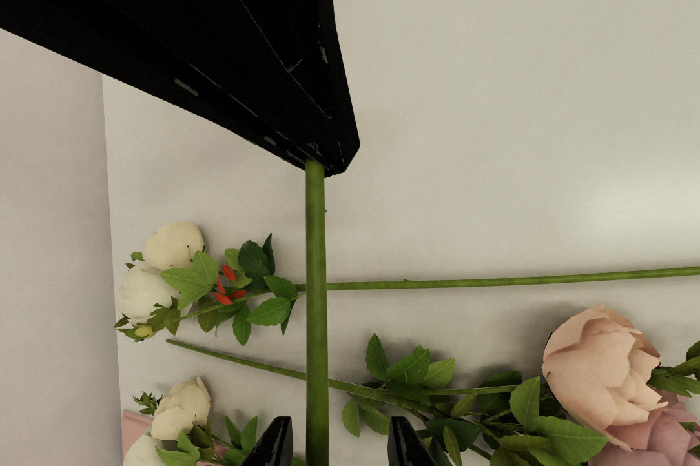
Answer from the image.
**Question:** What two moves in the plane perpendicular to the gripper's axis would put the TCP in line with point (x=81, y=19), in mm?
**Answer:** Move 44mm left and 100mm up.

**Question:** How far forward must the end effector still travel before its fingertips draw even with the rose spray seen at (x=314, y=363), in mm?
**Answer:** 5mm ahead.

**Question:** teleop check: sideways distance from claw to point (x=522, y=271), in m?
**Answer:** Roughly 0.117m right for point (x=522, y=271).

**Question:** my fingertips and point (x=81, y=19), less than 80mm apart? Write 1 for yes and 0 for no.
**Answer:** 0

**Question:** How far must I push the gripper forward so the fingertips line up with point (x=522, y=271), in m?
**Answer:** About 0.120m along the axis.

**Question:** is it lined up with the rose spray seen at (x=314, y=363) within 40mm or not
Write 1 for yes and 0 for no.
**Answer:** 1

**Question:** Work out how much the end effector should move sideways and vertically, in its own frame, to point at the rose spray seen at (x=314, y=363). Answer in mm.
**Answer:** The gripper should go 7mm left and 21mm up.

